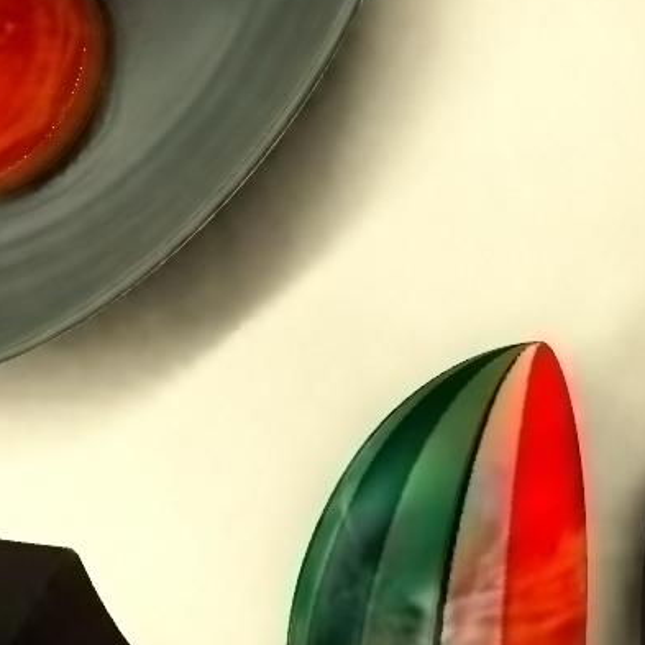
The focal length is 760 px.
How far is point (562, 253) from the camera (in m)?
0.181
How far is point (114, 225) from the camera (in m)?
0.175
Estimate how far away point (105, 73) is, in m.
0.177
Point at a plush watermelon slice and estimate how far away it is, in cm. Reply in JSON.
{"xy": [480, 524], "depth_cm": 12.2}
